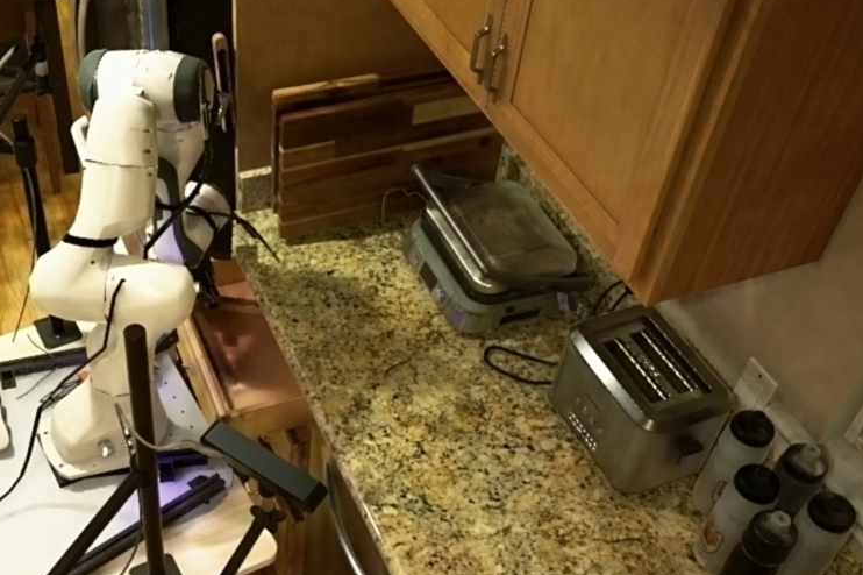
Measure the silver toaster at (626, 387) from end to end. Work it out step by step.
Actual span ~ 33.1 cm
Edge pixels: (571, 324), (698, 470)
Apparent span = sqrt((698 - 571)**2 + (470 - 324)**2) = 194 px
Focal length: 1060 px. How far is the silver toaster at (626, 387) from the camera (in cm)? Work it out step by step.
Distance = focal length * actual span / apparent span = 1060 * 33.1 / 194 = 180.9 cm
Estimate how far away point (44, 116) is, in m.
3.547
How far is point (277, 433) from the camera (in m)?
2.243
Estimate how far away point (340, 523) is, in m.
1.892
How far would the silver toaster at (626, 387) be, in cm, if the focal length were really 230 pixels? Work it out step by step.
Distance = focal length * actual span / apparent span = 230 * 33.1 / 194 = 39.2 cm
